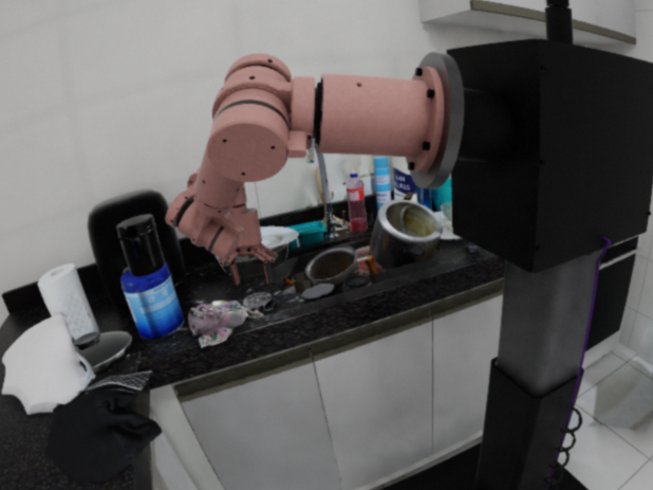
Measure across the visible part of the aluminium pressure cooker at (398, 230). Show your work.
Real size ≈ 22.1 cm
Edge pixels: (370, 239), (440, 219)
Size in pixels = √((440 - 370)² + (239 - 219)²) = 73 px
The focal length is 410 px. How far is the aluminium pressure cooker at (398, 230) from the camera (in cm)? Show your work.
Distance from the camera = focal length × real size / size in pixels = 410 × 22.1 / 73 = 124.1 cm
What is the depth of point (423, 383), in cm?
124.5
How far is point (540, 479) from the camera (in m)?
0.803
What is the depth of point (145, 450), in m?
0.610
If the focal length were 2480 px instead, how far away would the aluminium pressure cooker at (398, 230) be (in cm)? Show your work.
Distance from the camera = focal length × real size / size in pixels = 2480 × 22.1 / 73 = 750.8 cm
